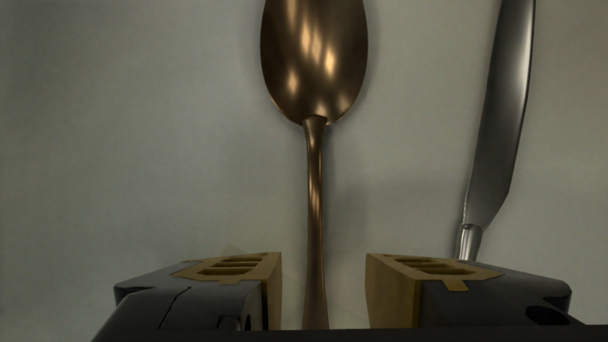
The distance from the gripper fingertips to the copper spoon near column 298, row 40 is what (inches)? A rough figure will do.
4 in
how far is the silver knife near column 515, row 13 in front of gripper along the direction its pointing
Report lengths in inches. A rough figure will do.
2 in
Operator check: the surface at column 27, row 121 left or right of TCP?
Left
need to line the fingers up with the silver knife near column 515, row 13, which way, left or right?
Right
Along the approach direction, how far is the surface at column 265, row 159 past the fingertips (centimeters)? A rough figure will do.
5 cm
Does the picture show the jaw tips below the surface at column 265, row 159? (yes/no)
Yes
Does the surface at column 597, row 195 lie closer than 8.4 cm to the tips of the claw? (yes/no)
No
